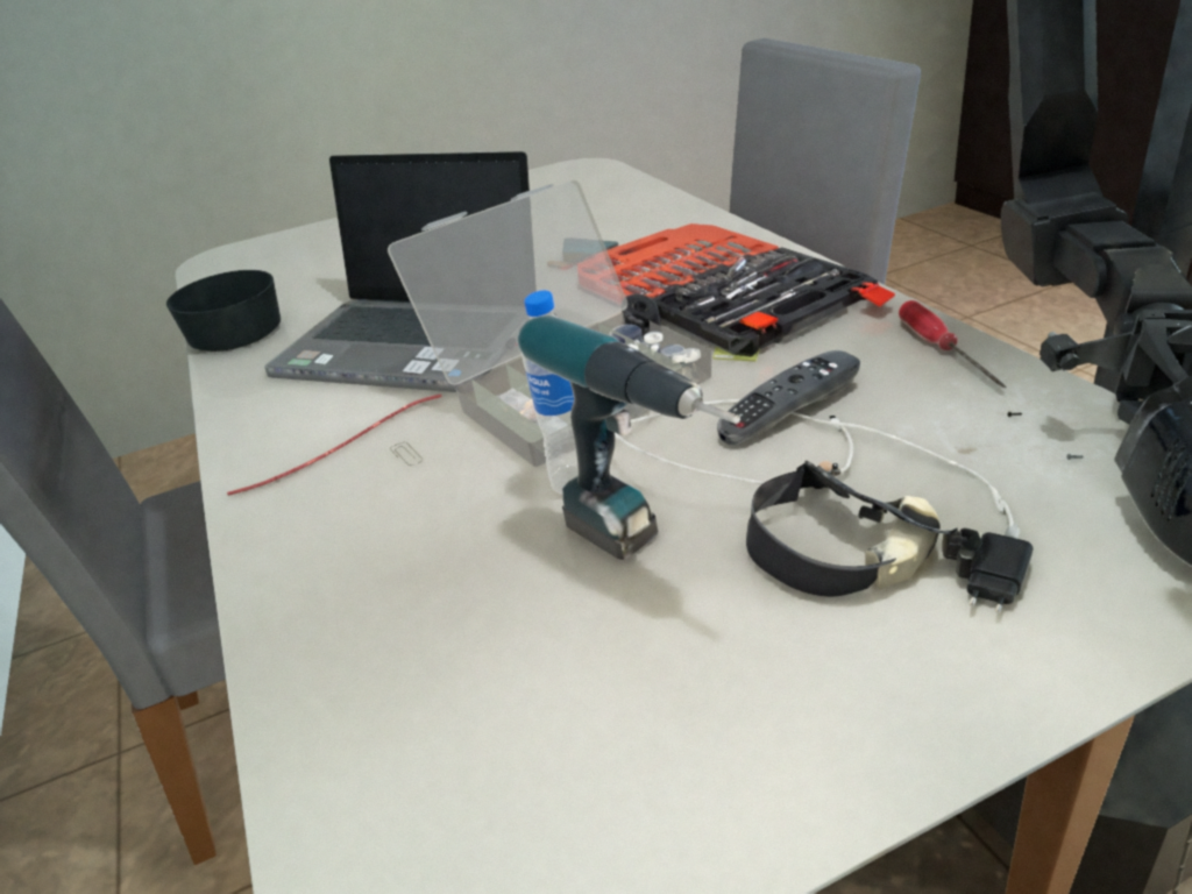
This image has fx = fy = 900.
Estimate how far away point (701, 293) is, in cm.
124.1
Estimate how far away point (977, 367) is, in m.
1.025
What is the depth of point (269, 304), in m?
1.335
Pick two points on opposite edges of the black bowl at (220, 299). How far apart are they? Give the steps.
True size ≈ 14.4 cm
Opposite edges: (177, 323), (276, 298)
Size in the image = √((276 − 177)² + (323 − 298)²) = 102 px
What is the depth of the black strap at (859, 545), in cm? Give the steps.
True size ≈ 8.9 cm
Opposite edges: (843, 595), (875, 499)
Size in the image = √((875 − 843)² + (595 − 499)²) = 101 px
Distance = focal length × true size / size in the image = 900 × 8.9 / 101 = 79.3 cm
